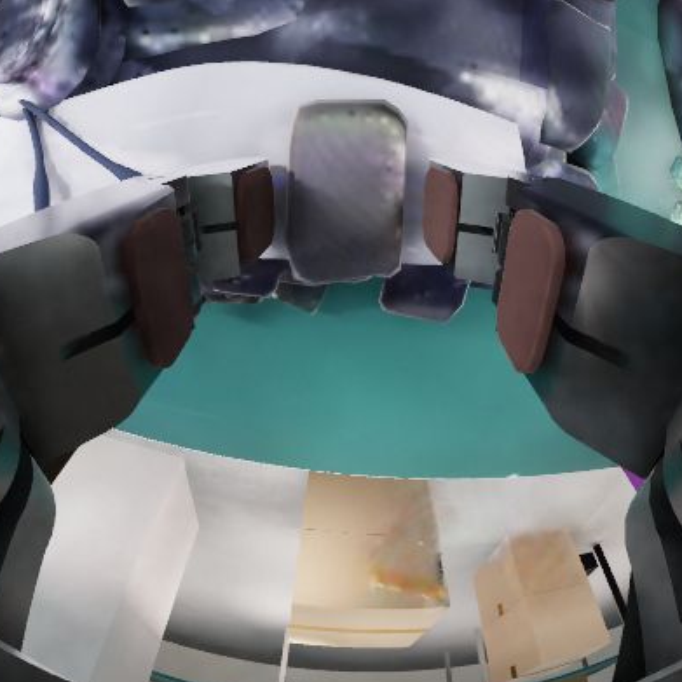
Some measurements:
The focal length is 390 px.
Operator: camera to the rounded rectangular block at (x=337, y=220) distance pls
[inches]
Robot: About 5.3 in
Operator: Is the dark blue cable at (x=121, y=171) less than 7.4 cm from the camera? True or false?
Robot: False
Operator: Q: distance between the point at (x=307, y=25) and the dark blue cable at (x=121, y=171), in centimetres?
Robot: About 10.3 cm
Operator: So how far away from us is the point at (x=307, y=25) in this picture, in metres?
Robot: About 0.127 m
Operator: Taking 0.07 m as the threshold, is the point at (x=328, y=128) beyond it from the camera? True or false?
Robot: True
